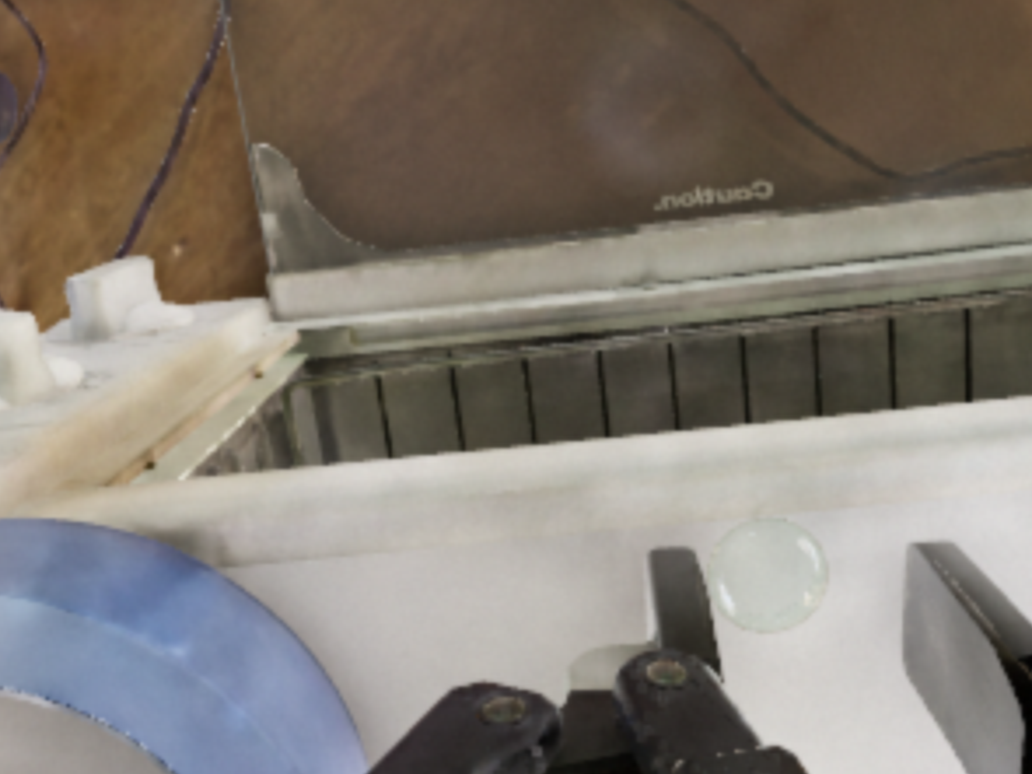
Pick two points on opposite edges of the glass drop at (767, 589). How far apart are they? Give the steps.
Actual size ≈ 1.8 cm
Opposite edges: (767, 519), (767, 633)
Size in the image = 633 - 519 = 114 px
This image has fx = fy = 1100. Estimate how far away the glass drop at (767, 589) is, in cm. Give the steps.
Distance from the camera = focal length × actual size / size in the image = 1100 × 1.8 / 114 = 17.4 cm
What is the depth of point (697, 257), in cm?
33.7
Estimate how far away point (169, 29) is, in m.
0.348
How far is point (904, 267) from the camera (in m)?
0.330
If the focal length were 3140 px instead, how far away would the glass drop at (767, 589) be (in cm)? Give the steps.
Distance from the camera = focal length × actual size / size in the image = 3140 × 1.8 / 114 = 49.6 cm
